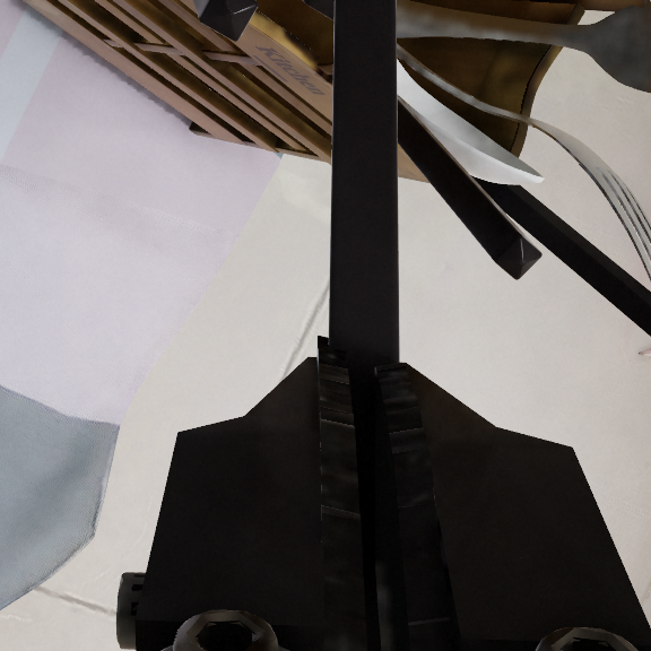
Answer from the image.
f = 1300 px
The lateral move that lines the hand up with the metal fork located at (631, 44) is 8.4 cm right.
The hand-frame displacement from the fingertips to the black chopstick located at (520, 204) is 5.3 cm right, 3.9 cm down and 22.1 cm forward.
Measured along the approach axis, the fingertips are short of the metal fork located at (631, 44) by 24.5 cm.
